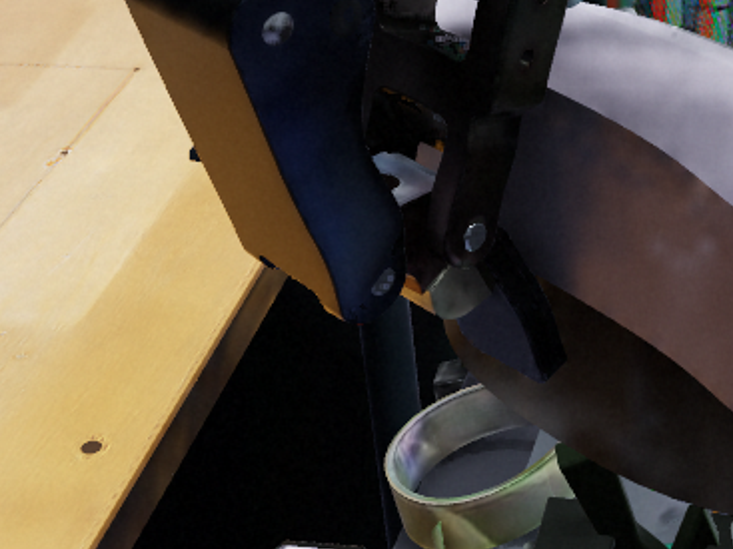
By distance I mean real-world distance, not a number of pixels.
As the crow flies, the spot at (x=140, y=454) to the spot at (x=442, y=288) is 44.2 cm.
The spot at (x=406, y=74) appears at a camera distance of 25.5 cm.
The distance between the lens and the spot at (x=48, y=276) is 80.8 cm.
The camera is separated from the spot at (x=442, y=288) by 26.2 cm.
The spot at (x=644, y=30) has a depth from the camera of 28.1 cm.
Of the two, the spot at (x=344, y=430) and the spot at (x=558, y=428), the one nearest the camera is the spot at (x=558, y=428).
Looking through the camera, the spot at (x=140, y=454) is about 68.5 cm away.
